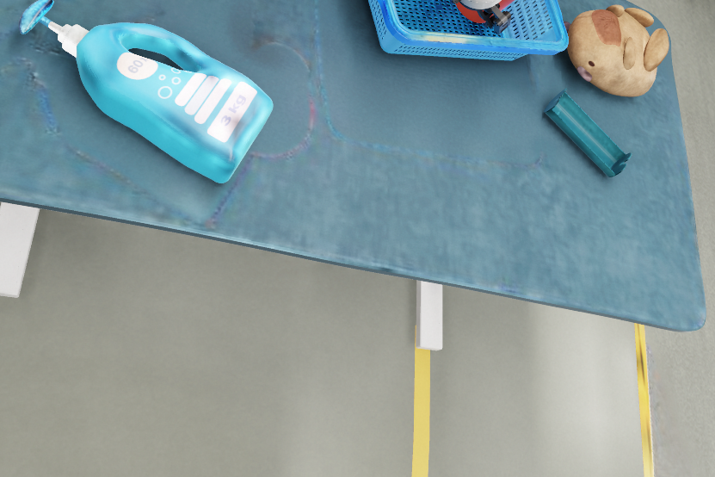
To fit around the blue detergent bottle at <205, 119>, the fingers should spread 0.13 metres.
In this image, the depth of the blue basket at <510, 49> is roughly 0.96 metres.
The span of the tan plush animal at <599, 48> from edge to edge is 0.19 metres.
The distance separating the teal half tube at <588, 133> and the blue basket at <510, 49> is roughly 0.25 metres.
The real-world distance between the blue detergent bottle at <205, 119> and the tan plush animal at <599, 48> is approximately 0.72 metres.
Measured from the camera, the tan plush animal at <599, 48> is 1.08 metres away.
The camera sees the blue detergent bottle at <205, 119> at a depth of 0.72 metres.
